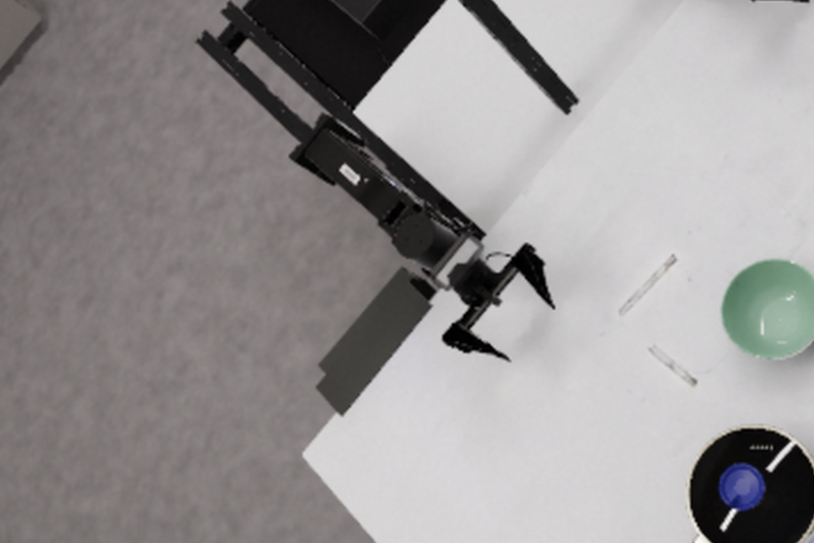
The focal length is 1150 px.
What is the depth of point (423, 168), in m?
1.85
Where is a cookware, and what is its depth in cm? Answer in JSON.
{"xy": [762, 477], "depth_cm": 130.1}
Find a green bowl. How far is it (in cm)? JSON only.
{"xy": [783, 301], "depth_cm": 148.3}
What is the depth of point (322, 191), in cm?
283.2
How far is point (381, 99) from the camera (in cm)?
192.6
